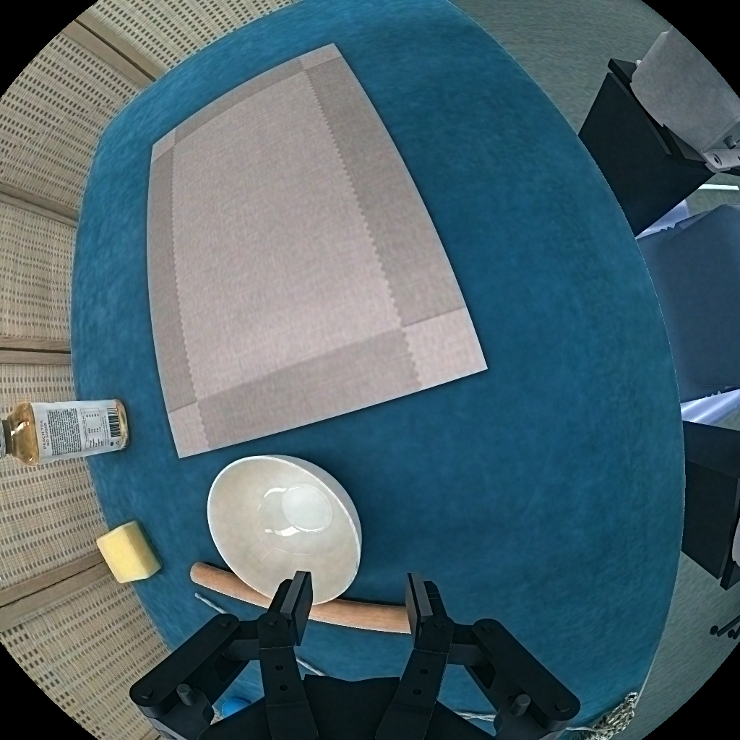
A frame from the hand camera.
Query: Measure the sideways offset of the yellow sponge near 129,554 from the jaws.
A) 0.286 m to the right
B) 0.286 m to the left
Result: B)
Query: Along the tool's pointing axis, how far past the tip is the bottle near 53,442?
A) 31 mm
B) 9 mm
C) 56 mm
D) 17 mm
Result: C)
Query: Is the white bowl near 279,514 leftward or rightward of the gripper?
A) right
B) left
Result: B)
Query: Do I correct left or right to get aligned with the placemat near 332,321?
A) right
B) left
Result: B)
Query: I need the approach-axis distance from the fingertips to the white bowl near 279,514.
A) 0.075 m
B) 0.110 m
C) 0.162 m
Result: B)
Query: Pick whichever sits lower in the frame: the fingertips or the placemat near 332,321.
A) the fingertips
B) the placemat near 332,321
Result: A)
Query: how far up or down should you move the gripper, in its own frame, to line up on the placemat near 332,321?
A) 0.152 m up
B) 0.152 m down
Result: A)
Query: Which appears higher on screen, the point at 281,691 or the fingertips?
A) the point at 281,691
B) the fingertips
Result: B)
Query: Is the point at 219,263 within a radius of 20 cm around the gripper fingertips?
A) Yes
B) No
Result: B)
